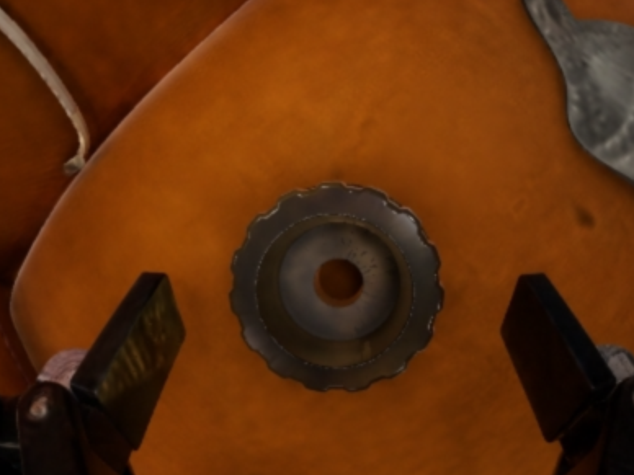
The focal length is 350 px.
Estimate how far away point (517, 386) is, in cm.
11.3
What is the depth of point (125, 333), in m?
0.056
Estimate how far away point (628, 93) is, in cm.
10.6
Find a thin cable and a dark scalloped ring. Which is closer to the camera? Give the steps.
Thin cable: at (18, 33), depth ≈ 7.1 cm
Dark scalloped ring: at (267, 273), depth ≈ 9.6 cm
Depths: 7.1 < 9.6
Answer: thin cable
